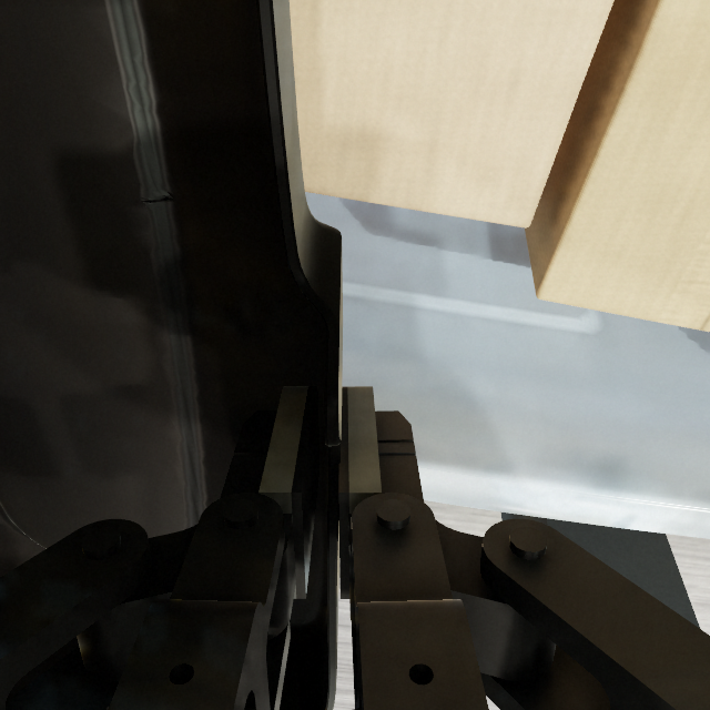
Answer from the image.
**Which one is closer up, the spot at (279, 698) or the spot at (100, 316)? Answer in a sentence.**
In the comparison between the spot at (279, 698) and the spot at (100, 316), the closer to the camera is the spot at (279, 698).

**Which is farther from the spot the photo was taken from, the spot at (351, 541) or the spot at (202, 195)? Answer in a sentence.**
Of the two, the spot at (351, 541) and the spot at (202, 195), the farther is the spot at (202, 195).

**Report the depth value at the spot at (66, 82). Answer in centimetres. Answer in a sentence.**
The range from the camera to the spot at (66, 82) is 12.1cm.

